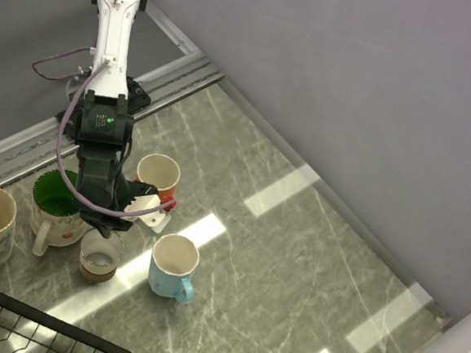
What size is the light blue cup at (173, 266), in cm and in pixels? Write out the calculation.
Real size ≈ 12.0 cm
Endpoints: (169, 297), (178, 234)
Size in the image = sqrt((178 - 169)^2 + (297 - 234)^2) = 64 px
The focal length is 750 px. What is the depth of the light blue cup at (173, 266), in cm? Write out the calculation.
Depth = focal length * real size / size in the image = 750 * 12.0 / 64 = 140.6 cm
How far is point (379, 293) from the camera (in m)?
1.455
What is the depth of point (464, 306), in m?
1.414
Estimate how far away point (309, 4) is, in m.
1.394
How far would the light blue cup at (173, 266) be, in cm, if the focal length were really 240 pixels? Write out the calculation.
Depth = focal length * real size / size in the image = 240 * 12.0 / 64 = 45.0 cm
